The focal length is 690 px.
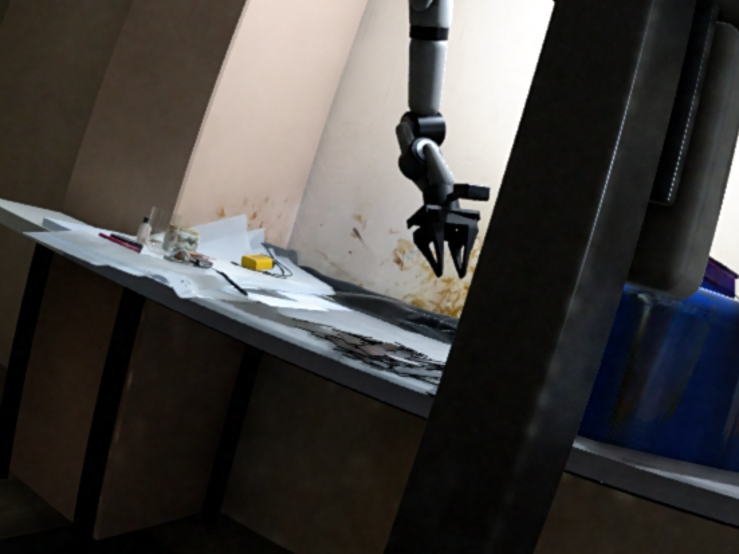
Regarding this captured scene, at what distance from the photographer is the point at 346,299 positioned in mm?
1617

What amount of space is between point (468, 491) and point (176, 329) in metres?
1.109

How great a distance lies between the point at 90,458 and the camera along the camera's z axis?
1.336 meters

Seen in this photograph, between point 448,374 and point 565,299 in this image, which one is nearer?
point 565,299

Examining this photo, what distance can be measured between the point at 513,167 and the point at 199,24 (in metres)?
1.113

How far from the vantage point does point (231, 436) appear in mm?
1761

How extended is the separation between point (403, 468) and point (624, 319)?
3.089 ft

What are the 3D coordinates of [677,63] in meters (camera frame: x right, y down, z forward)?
(0.285, -0.197, 0.574)

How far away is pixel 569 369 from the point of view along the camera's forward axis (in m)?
0.555

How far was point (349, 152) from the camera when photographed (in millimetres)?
1775

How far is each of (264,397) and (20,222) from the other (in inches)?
32.46

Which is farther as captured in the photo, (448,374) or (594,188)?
(448,374)

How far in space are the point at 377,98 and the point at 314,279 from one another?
0.501m

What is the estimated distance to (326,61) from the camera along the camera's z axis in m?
1.725

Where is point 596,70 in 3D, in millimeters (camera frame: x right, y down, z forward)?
(191, -174, 543)

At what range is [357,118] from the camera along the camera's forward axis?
1.772 meters

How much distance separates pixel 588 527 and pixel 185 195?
3.781 feet

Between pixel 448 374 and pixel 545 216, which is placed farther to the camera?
pixel 448 374

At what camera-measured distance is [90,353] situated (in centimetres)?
150.4

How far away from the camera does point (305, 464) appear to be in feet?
5.778

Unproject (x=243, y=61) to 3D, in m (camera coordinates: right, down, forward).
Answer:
(-0.283, -0.472, 1.455)
